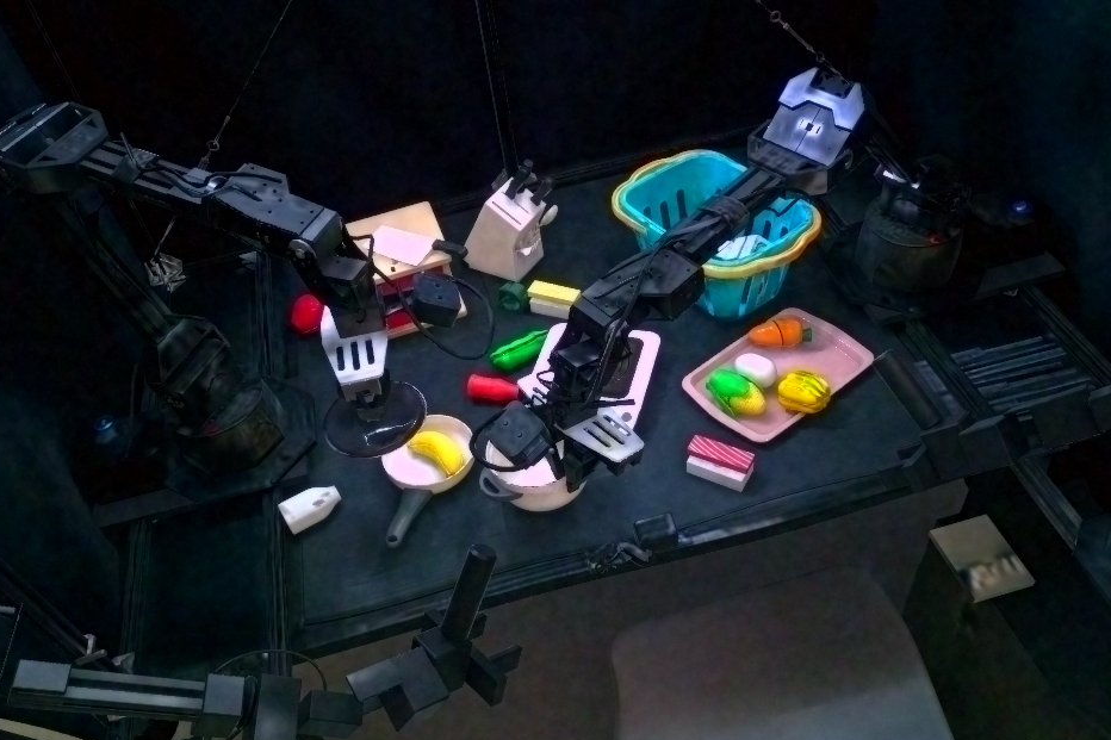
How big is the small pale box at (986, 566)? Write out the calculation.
Actual size: about 11.5 cm
Edges: (957, 522), (1004, 593)
Apparent size = sqrt((1004 - 957)^2 + (593 - 522)^2) = 85 px
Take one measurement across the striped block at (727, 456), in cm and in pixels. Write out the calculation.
Actual size: about 7.6 cm
Edges: (690, 443), (752, 465)
Apparent size = sqrt((752 - 690)^2 + (465 - 443)^2) = 66 px
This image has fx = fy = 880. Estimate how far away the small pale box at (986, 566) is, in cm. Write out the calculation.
Depth = focal length * actual size / apparent size = 880 * 11.5 / 85 = 119.1 cm
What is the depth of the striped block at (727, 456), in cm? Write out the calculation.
Depth = focal length * actual size / apparent size = 880 * 7.6 / 66 = 101.3 cm
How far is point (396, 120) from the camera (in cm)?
135.8
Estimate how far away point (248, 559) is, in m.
1.054
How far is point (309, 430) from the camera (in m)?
1.139
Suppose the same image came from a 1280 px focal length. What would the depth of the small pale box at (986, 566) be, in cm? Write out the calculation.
Depth = focal length * actual size / apparent size = 1280 * 11.5 / 85 = 173.2 cm
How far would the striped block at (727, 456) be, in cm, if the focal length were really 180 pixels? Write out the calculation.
Depth = focal length * actual size / apparent size = 180 * 7.6 / 66 = 20.7 cm
